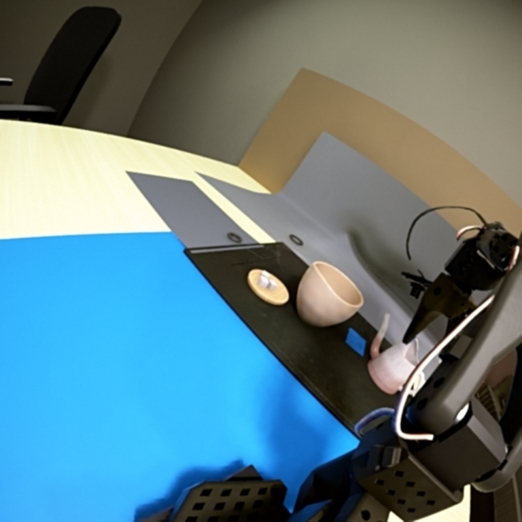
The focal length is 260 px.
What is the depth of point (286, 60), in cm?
107.8
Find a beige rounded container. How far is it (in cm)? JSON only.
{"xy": [315, 300], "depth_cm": 29.6}
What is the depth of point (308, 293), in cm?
30.1
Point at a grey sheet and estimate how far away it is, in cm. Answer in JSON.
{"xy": [192, 202], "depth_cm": 44.5}
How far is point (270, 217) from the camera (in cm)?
62.5
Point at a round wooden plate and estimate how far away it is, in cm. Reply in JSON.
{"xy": [267, 295], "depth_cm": 32.5}
